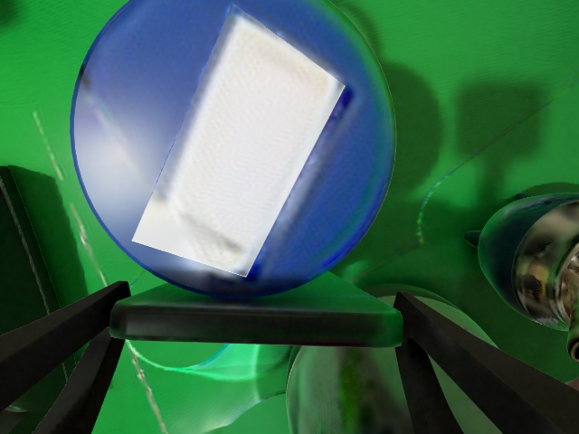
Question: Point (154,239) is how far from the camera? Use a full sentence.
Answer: The estimated depth of point (154,239) from the camera is 9.4 cm.

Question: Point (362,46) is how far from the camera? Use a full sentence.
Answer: The estimated depth of point (362,46) from the camera is 8.7 cm.

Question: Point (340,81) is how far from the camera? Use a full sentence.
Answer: The estimated depth of point (340,81) from the camera is 8.7 cm.

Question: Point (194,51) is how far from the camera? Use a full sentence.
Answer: The estimated depth of point (194,51) from the camera is 8.6 cm.

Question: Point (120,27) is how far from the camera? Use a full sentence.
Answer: The estimated depth of point (120,27) from the camera is 8.4 cm.

